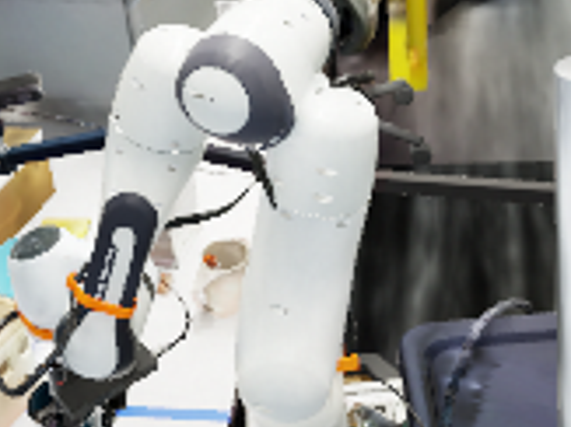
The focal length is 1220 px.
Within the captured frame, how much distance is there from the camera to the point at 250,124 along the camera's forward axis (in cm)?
114.1

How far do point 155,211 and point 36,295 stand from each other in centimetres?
24.0

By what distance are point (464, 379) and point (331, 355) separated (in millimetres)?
307

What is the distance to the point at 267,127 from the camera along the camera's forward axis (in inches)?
45.32

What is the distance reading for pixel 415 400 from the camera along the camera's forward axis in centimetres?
151.2

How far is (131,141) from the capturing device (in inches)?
49.94

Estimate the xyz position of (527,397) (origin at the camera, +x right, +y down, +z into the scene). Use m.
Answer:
(0.282, 0.219, 1.522)

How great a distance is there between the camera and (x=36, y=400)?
5.564 ft

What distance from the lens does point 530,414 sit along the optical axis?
1.50m

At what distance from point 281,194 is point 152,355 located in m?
0.38

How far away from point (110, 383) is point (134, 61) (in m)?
0.44

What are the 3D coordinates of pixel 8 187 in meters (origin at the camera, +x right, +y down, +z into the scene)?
(-0.486, -0.047, 2.105)

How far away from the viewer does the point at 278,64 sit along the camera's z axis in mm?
1148

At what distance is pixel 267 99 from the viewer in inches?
44.58

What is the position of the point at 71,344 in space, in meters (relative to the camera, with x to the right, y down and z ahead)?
(-0.240, 0.149, 1.361)

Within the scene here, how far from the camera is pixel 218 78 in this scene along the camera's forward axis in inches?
44.19
